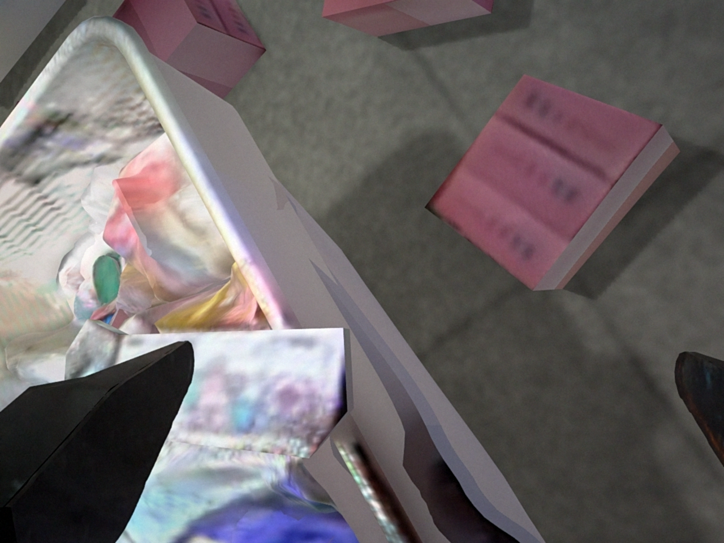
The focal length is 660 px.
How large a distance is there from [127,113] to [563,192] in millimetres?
199

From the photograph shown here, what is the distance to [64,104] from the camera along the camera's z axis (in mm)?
283

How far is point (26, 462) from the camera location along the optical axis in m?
0.072

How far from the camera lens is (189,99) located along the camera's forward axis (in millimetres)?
270

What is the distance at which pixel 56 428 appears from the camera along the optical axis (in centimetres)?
7.9

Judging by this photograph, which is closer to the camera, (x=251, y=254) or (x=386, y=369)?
(x=251, y=254)

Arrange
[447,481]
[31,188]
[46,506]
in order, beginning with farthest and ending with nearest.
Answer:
[31,188]
[447,481]
[46,506]

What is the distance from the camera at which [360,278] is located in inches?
16.01

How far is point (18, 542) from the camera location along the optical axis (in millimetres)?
66

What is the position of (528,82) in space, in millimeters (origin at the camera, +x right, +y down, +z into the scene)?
(73, -83, 291)

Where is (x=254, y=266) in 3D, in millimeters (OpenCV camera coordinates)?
(-36, -2, 225)

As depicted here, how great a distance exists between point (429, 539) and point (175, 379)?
0.138 m

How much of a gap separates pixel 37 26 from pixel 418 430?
0.527m

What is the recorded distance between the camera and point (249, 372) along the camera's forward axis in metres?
0.211

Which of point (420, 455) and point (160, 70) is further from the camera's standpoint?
point (160, 70)

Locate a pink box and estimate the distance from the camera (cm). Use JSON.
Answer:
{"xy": [533, 194], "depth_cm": 29.9}

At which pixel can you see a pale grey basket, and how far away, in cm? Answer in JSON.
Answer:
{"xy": [439, 447], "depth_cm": 24.9}

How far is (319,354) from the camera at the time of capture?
203 millimetres

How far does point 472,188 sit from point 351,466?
0.156 m
